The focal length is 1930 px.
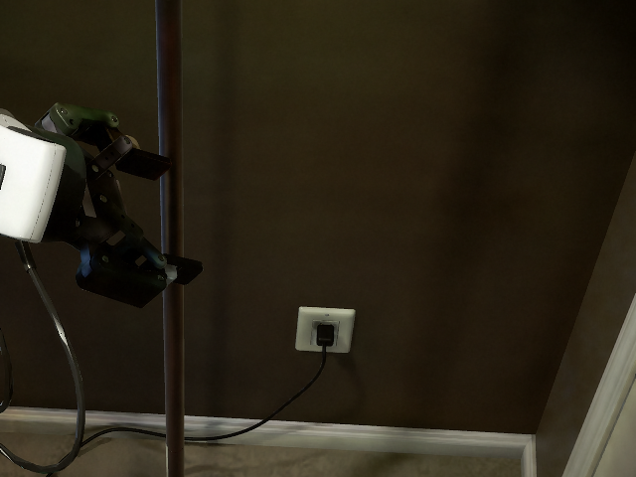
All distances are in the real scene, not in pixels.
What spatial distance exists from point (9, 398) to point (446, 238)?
3.616 feet

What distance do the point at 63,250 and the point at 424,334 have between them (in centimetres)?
47.6

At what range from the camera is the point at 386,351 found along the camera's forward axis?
8.166 ft

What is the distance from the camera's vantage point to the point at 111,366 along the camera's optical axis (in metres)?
2.550

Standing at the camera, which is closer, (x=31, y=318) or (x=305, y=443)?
(x=31, y=318)

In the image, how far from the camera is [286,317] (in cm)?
242.0

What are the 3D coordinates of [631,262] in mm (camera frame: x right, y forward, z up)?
(335, 2062, -26)

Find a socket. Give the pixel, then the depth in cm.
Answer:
[346, 331], 243.3 cm

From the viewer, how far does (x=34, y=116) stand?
2.057m

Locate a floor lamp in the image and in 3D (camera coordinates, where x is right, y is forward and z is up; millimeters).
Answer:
[166,111], at (-127, 1620, 107)

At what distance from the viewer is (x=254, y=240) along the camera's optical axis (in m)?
2.263

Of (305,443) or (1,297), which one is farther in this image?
(305,443)

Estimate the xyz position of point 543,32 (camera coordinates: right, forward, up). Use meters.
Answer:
(0.222, 1.902, 0.203)

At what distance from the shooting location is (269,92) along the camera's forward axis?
200.5 cm

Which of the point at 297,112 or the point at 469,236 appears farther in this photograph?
the point at 469,236

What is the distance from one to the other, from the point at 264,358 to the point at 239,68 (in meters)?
0.639

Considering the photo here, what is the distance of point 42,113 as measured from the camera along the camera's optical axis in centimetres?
205.1

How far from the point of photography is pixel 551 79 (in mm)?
1969

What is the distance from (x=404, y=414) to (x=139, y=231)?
1.380 metres
